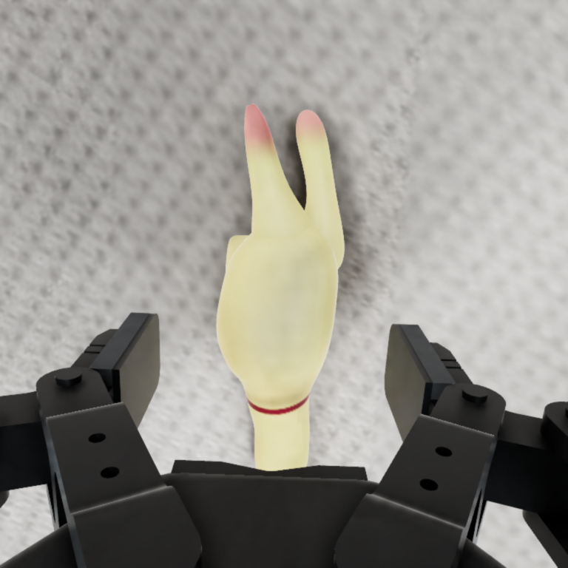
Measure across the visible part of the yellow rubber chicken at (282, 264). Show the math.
True size ≈ 12.9 cm
Edges: (255, 464), (304, 110)
Apparent size = √((304 − 255)² + (464 − 110)²) = 357 px
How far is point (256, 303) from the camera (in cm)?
17.1
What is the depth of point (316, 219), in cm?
18.1
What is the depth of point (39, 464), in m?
0.106
